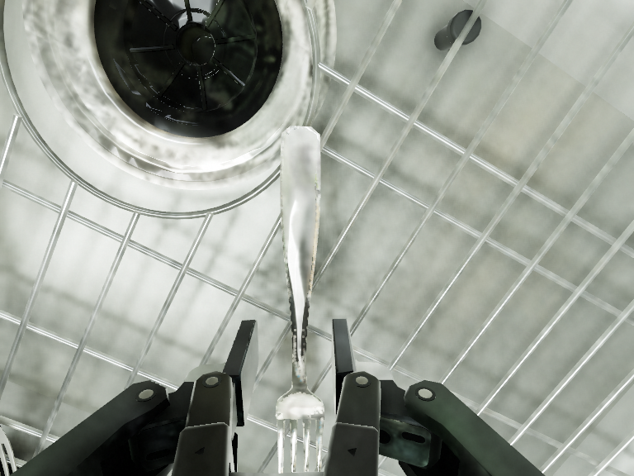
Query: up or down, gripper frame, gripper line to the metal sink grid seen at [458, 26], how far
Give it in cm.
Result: 12.3 cm up
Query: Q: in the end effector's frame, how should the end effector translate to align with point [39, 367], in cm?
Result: 14.4 cm to the left; 4.0 cm down
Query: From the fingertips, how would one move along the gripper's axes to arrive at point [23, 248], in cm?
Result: 13.6 cm to the left; 3.0 cm up; 3.4 cm forward
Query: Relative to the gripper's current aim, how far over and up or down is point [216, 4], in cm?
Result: 3.7 cm to the left; 14.1 cm up
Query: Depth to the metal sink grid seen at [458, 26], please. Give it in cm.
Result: Approximately 13.7 cm
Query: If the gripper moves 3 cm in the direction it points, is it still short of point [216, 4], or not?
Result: Yes
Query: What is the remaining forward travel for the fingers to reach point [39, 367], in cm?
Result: Approximately 3.4 cm
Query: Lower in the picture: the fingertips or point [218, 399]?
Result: Point [218, 399]
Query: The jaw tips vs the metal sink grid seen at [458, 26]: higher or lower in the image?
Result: Lower
